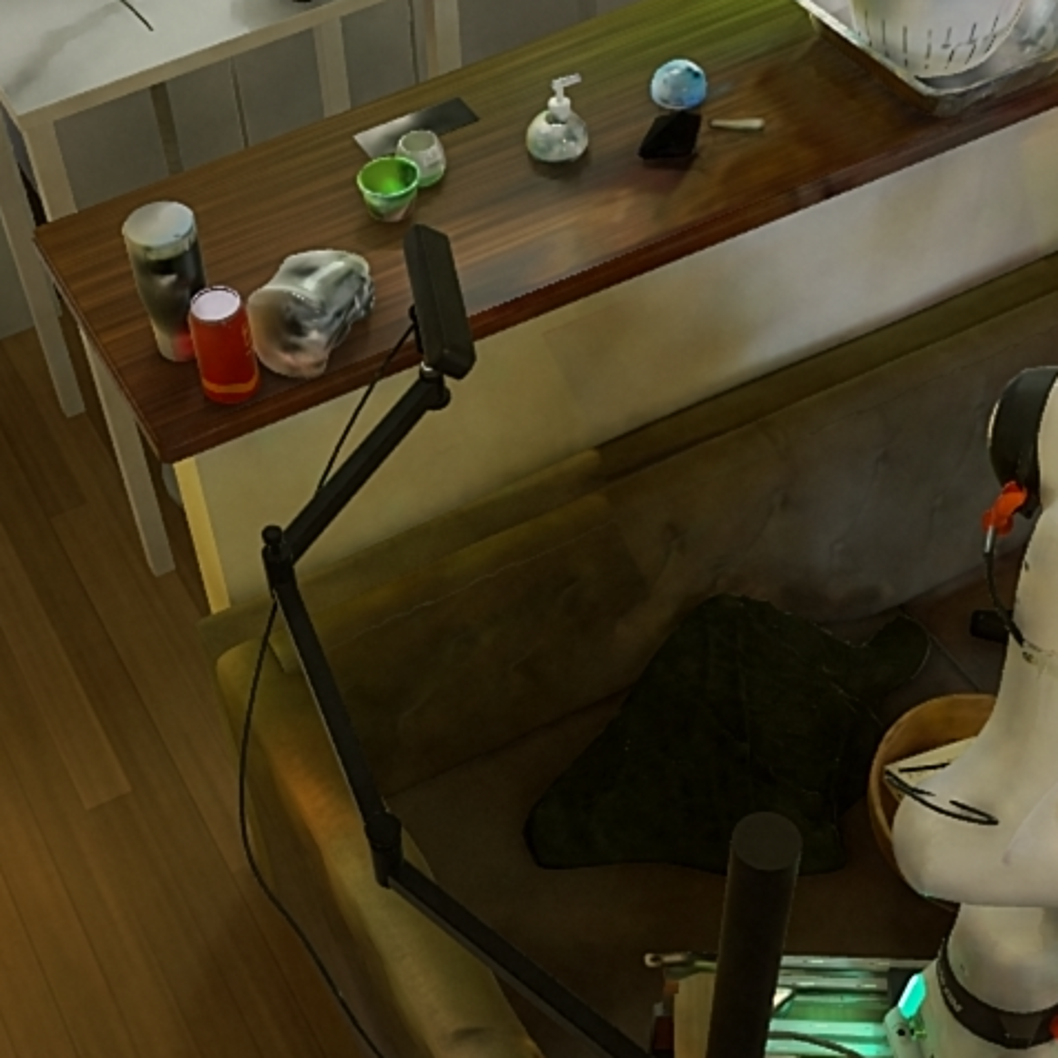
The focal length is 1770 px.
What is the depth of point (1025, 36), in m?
2.214
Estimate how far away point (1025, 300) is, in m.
2.466
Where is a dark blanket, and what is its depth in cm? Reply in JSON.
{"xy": [806, 735], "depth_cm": 232.6}
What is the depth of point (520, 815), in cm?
233.2
